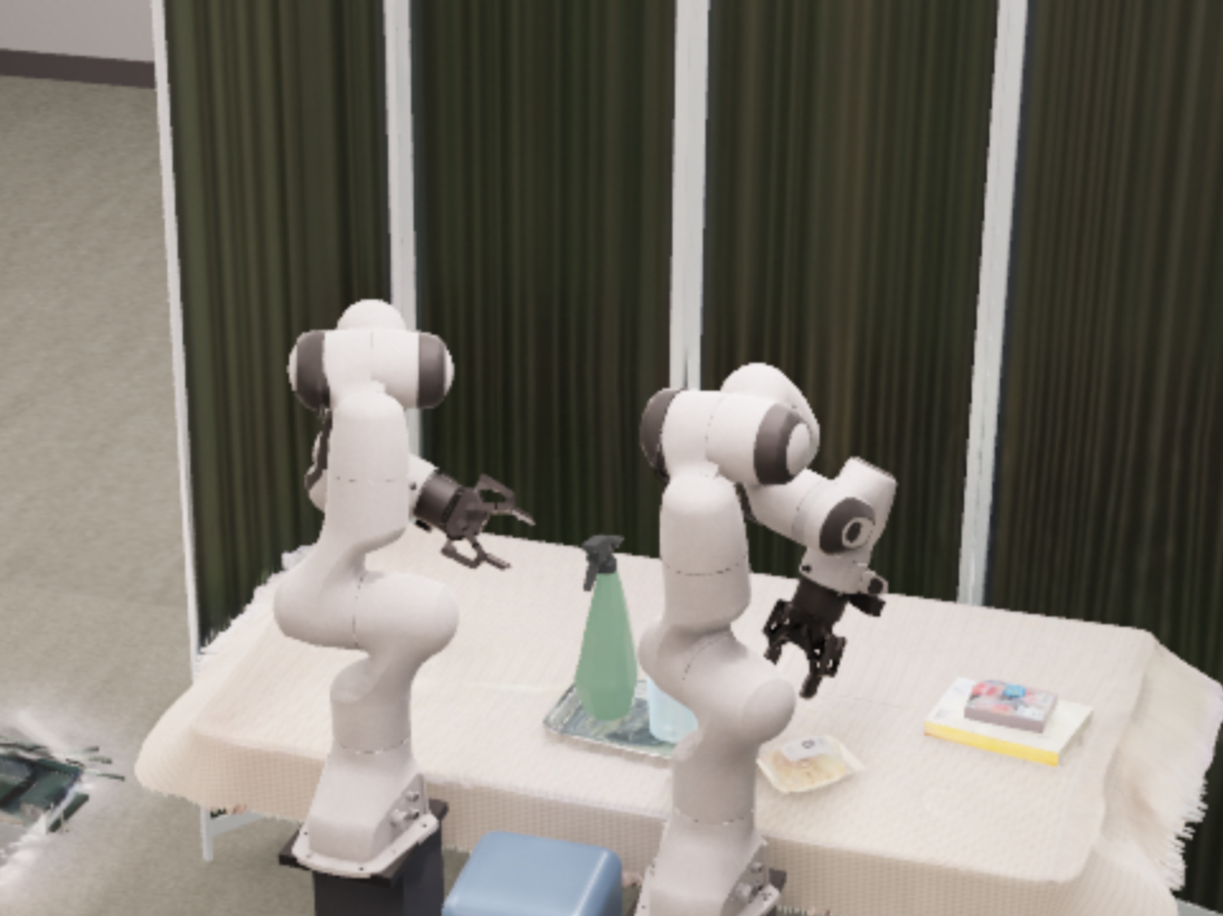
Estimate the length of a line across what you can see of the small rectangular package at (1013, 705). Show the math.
True span: about 12.3 cm
Edge pixels: (969, 697), (1052, 713)
Span in pixels = sqrt((1052 - 969)^2 + (713 - 697)^2) = 85 px
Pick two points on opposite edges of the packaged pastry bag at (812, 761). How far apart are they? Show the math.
True span: about 12.1 cm
Edge pixels: (769, 780), (844, 748)
Span in pixels = sqrt((844 - 769)^2 + (780 - 748)^2) = 82 px
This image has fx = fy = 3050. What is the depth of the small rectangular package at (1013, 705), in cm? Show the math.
Depth = focal length * true span / span in pixels = 3050 * 12.3 / 85 = 441.4 cm
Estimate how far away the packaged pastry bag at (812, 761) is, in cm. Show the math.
Depth = focal length * true span / span in pixels = 3050 * 12.1 / 82 = 450.1 cm
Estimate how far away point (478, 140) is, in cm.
507.4
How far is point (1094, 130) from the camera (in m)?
4.70
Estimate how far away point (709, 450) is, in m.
3.81
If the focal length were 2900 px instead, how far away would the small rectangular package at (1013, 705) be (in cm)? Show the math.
Depth = focal length * true span / span in pixels = 2900 * 12.3 / 85 = 419.6 cm
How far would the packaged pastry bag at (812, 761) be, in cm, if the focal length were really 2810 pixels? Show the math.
Depth = focal length * true span / span in pixels = 2810 * 12.1 / 82 = 414.6 cm
